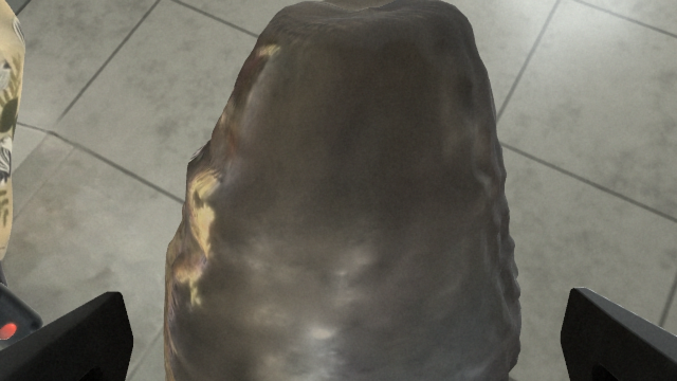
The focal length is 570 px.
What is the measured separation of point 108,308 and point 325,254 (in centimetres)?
4.5

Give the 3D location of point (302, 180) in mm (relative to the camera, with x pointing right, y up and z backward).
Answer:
(-6, 2, -96)

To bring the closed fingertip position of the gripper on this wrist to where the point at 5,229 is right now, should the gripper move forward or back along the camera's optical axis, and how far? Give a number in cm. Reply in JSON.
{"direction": "forward", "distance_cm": 66.4}

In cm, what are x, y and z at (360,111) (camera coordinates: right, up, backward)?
(0.4, 1.3, -9.4)

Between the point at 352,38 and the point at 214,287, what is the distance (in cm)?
4.9

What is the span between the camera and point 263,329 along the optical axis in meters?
0.098

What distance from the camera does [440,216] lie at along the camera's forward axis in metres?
0.094

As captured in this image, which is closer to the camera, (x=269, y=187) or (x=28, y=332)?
(x=269, y=187)

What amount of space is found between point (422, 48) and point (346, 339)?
0.050 m

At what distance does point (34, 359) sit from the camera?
83 millimetres

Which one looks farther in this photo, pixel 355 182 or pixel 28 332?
pixel 28 332

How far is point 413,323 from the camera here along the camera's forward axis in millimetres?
97

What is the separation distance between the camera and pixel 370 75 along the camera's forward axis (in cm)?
9.4

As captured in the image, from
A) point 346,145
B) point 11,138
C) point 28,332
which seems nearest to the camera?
point 346,145

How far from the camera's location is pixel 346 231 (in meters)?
0.090

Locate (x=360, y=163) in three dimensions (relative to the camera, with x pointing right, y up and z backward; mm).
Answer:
(4, 4, -95)

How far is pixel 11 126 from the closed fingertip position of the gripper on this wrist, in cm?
81.6

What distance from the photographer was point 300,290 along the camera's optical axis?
0.308 feet

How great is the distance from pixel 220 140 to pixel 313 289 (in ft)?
0.109

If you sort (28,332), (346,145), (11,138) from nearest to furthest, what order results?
1. (346,145)
2. (28,332)
3. (11,138)

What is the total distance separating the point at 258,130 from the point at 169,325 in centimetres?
4.5

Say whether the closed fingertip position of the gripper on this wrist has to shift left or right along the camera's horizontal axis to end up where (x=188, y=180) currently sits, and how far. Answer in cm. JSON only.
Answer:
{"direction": "left", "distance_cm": 3.0}

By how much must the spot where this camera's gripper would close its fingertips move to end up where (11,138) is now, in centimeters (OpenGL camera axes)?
(-45.6, 9.8, -67.6)

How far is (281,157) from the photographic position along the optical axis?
0.097 meters

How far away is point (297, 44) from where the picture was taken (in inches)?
3.83

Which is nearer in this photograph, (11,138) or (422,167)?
(422,167)
